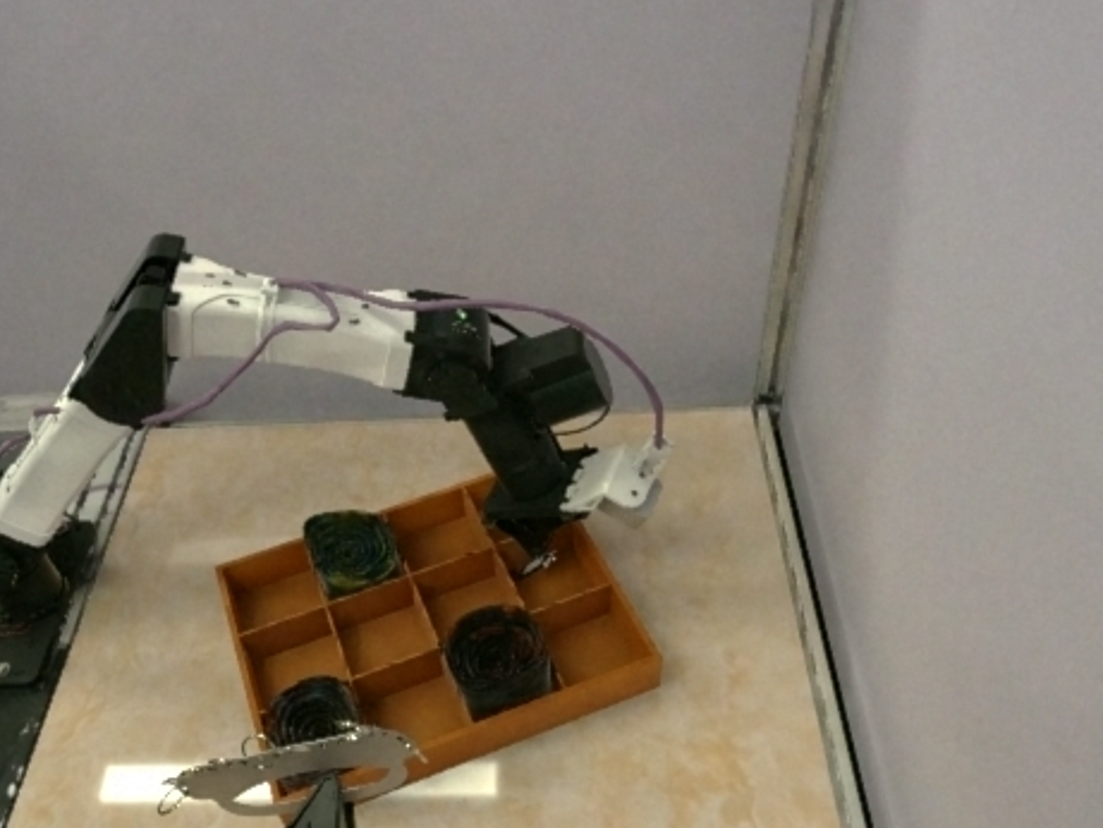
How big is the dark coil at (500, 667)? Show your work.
True span: about 9.1 cm
Opposite edges: (478, 608), (516, 708)
Span in pixels = sqrt((516 - 478)^2 + (708 - 608)^2) = 107 px
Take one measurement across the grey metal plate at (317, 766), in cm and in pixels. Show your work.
True span: about 15.2 cm
Opposite edges: (172, 790), (416, 750)
Span in pixels = sqrt((416 - 172)^2 + (790 - 750)^2) = 247 px
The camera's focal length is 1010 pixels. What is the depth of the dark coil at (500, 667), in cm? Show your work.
Depth = focal length * true span / span in pixels = 1010 * 9.1 / 107 = 85.9 cm
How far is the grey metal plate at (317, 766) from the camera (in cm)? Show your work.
Depth = focal length * true span / span in pixels = 1010 * 15.2 / 247 = 62.2 cm
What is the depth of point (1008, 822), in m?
0.610
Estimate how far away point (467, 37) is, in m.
0.915
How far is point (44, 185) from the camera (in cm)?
104.5
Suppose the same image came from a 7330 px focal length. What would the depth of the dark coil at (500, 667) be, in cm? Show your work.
Depth = focal length * true span / span in pixels = 7330 * 9.1 / 107 = 623.4 cm
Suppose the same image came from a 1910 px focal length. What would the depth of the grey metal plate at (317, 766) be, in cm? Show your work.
Depth = focal length * true span / span in pixels = 1910 * 15.2 / 247 = 117.5 cm
